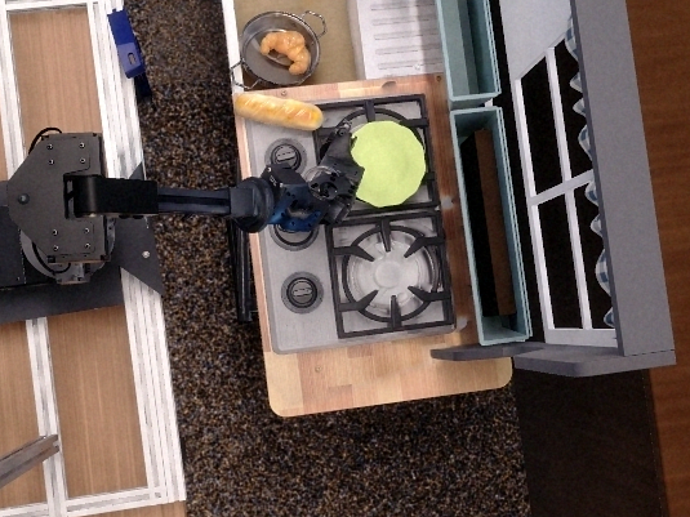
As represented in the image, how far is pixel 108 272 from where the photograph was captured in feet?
3.868

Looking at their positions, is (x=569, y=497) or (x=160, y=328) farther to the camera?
(x=569, y=497)

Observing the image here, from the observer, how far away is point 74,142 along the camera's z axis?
823 millimetres

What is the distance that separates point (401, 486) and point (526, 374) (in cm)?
28.7

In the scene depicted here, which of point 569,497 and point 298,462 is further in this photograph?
point 298,462

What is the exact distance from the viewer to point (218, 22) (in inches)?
70.05

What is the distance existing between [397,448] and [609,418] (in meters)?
0.528

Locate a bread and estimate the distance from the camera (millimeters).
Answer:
[294, 112], 1203 millimeters

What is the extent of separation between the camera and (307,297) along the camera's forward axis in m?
1.205

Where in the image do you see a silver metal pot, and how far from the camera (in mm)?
(259, 65), 1284 mm

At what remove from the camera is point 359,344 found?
1.227 metres

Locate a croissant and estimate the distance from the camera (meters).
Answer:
(297, 53), 1.278 meters

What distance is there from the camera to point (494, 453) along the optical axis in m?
1.772

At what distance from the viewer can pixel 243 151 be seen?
123.6cm

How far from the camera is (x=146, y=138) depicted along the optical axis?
69.14 inches

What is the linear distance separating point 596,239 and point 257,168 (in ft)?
1.381

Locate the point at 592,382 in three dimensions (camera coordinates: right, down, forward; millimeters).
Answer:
(322, 161, 1354)

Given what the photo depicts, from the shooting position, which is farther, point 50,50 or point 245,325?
point 245,325

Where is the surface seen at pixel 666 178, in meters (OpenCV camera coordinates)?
(0.348, -0.087, 1.127)

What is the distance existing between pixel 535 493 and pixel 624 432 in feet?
1.634
